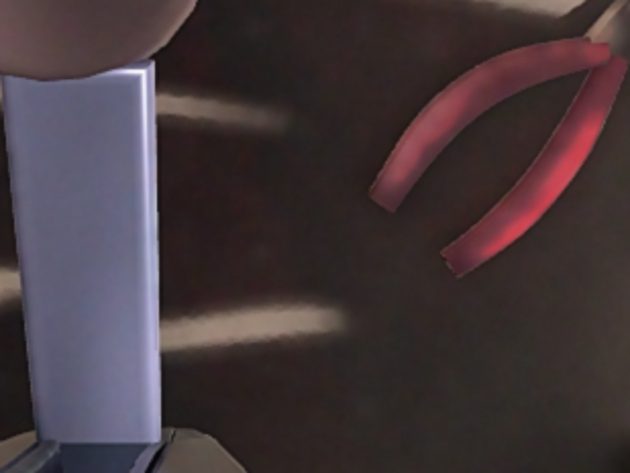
**What is the range offset of the point at (463, 247) behind the small blue wrench near (90, 131) (centimeters)? A rough figure will do. Spell it out.**
Twenty-four centimetres

**What is the range offset of the point at (586, 107) behind the point at (84, 469) (centimeters)? A rough figure will do. Spell it out.**
Twenty-two centimetres

**What is the range offset of the point at (386, 198) behind the point at (72, 455) (centimeters)? A rough figure will do. Spell it out.**
Twenty-three centimetres

**What's the depth of the point at (410, 125) in this frame (centimeters)? A rough figure will do. Spell it out.**
Twenty-nine centimetres

**What depth does the camera see the point at (586, 68) at (centimeters)? A rough figure will do. Spell it out.**
Twenty-nine centimetres

**Measure how far the small blue wrench near (90, 131) and the point at (586, 107) are from each other. Measure in centimeters. A rough figure will do. Spell it out.**
Twenty-five centimetres

